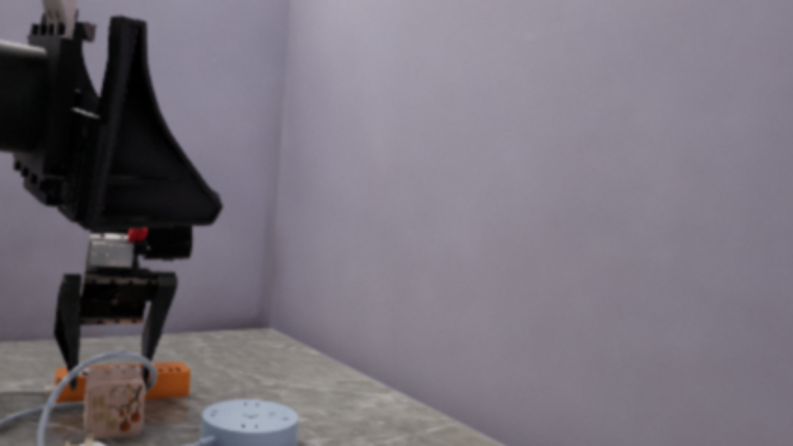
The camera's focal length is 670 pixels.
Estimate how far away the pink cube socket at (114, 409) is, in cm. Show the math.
Real size ~ 7.0 cm
Edge pixels: (114, 367), (114, 436)
Size in pixels = 436 - 367 = 69 px
Distance from the camera = focal length * real size / size in pixels = 670 * 7.0 / 69 = 68.0 cm
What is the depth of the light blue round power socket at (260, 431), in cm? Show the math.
Real size ~ 9.7 cm
Edge pixels: (201, 431), (298, 431)
Size in pixels = 298 - 201 = 97 px
Distance from the camera = focal length * real size / size in pixels = 670 * 9.7 / 97 = 67.0 cm
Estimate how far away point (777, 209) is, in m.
0.518
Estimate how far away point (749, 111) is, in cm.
54.2
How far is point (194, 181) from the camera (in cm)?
35.9
